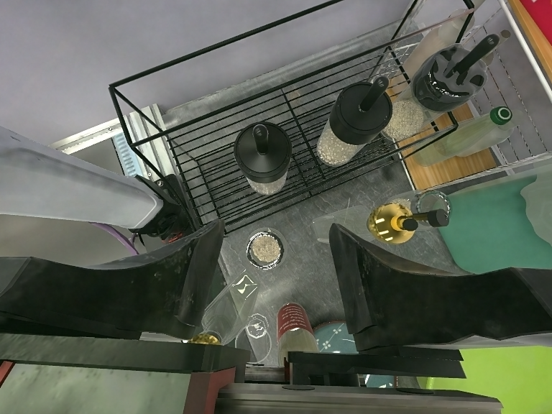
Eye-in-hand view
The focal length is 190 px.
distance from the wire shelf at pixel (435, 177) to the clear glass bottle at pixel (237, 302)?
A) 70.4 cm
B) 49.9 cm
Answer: B
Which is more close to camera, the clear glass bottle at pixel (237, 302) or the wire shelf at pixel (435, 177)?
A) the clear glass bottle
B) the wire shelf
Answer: A
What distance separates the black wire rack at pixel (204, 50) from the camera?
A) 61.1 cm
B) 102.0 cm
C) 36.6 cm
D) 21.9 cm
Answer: D
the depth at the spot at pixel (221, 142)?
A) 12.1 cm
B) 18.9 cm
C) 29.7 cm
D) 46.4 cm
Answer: D
